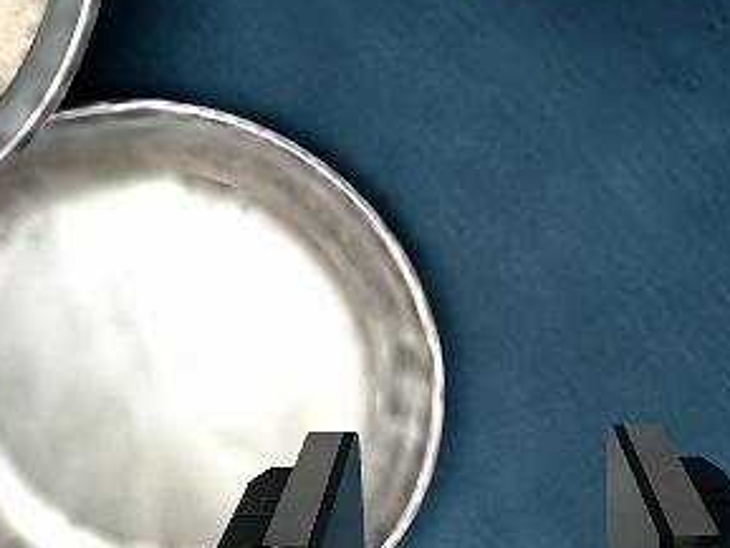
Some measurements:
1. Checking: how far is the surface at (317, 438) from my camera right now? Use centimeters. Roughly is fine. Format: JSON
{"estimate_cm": 15}
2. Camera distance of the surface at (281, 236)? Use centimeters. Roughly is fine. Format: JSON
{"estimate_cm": 27}
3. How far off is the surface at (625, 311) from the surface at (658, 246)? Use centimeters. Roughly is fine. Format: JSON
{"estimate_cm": 2}
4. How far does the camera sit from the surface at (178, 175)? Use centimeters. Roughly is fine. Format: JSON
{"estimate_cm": 27}
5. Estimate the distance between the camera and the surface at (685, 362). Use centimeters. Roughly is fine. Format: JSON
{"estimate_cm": 27}
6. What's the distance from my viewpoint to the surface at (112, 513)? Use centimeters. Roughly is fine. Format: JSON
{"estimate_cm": 29}
